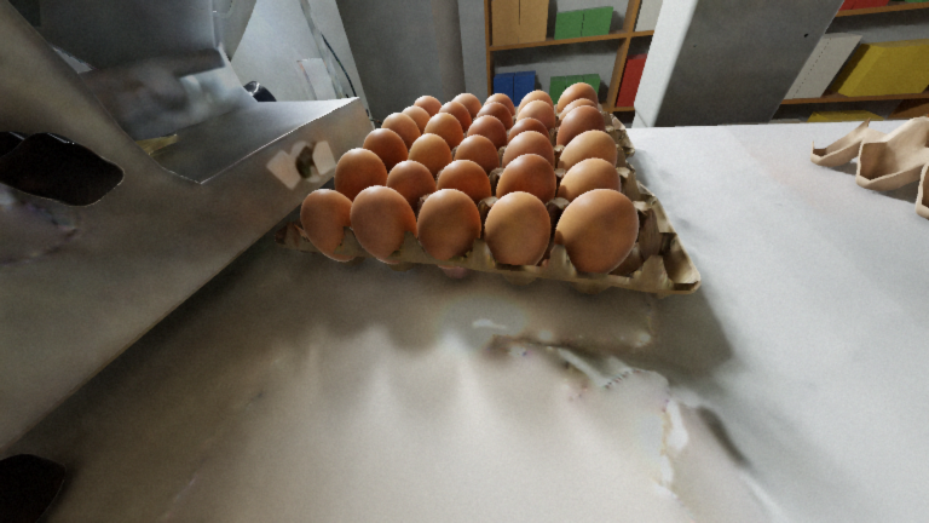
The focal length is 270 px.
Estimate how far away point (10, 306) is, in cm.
12.2
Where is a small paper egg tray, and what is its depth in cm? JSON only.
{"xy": [900, 154], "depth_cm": 23.5}
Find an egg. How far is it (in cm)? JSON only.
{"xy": [381, 216], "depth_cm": 17.6}
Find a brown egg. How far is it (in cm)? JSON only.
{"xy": [507, 228], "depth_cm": 15.7}
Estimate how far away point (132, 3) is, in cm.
24.5
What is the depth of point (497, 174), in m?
0.224
